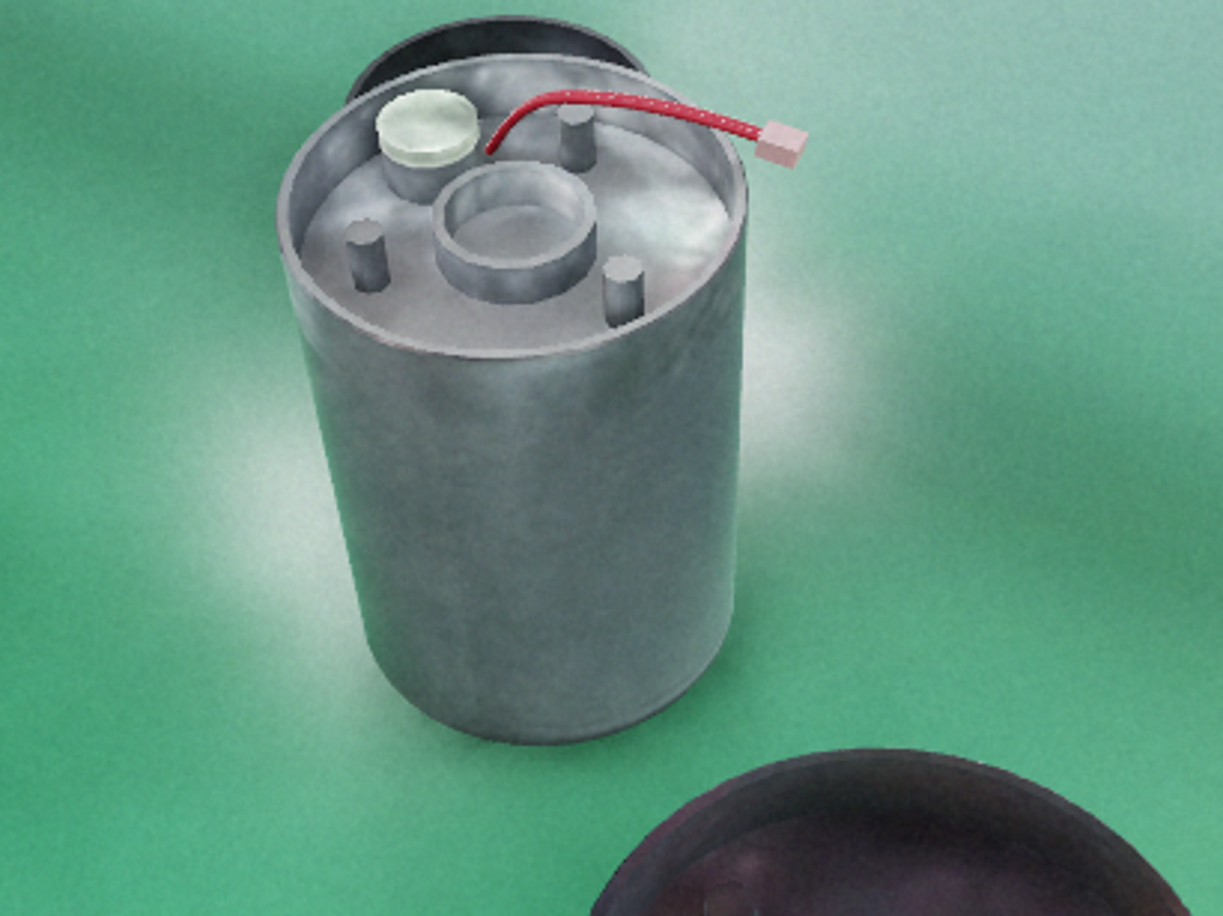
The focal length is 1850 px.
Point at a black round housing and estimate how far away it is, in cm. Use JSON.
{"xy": [490, 216], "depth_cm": 24.1}
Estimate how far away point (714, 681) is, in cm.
28.3
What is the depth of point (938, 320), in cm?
33.0
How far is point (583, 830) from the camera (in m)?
0.27
